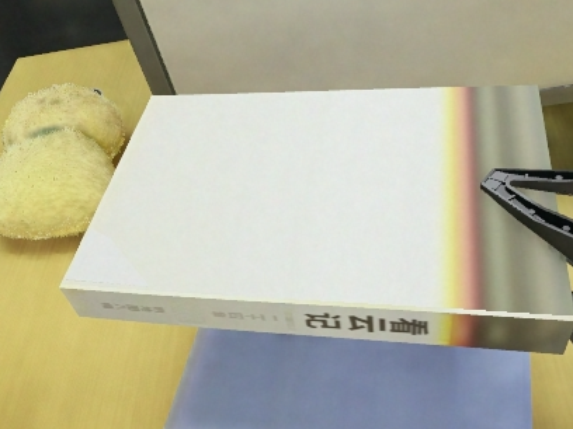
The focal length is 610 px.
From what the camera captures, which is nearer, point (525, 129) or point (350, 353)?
point (525, 129)

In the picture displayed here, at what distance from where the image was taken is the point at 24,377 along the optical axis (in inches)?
21.12

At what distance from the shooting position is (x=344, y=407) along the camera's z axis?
0.436 m

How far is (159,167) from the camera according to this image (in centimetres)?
35.3

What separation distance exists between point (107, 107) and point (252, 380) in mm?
362

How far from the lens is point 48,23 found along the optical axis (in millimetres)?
1003

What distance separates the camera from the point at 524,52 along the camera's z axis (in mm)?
440

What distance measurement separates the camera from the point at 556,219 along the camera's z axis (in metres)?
0.280

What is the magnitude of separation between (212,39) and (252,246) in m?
0.188

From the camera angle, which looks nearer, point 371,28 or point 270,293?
point 270,293

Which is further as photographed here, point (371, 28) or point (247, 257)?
point (371, 28)

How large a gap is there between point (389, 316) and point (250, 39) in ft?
0.777

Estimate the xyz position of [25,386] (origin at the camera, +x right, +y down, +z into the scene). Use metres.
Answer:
(-0.230, 0.151, 0.531)

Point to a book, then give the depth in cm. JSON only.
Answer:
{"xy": [219, 203], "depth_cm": 32.7}

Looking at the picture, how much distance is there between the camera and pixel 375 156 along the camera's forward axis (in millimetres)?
334

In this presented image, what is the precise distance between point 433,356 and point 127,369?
25.5 cm

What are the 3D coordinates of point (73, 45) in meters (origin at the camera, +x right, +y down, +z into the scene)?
(-0.373, -0.297, 1.040)

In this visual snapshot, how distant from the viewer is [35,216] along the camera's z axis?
0.579 m
